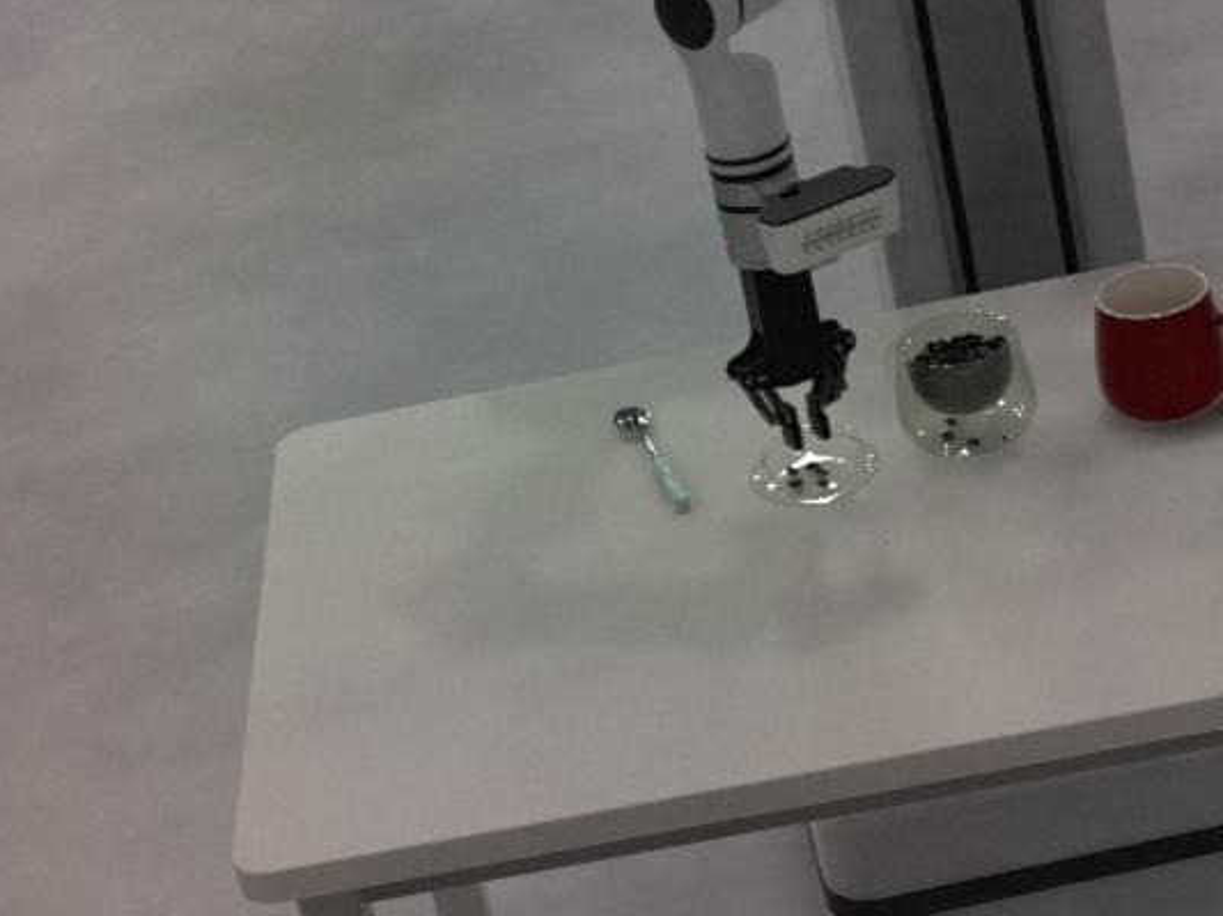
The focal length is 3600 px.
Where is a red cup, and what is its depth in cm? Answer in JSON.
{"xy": [1164, 315], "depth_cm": 245.3}
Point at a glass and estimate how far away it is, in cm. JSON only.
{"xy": [994, 398], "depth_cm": 248.1}
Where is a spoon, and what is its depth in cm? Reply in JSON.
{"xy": [680, 497], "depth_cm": 253.9}
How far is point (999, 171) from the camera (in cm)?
288.2
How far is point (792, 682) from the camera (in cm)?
231.4
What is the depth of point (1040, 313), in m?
2.68
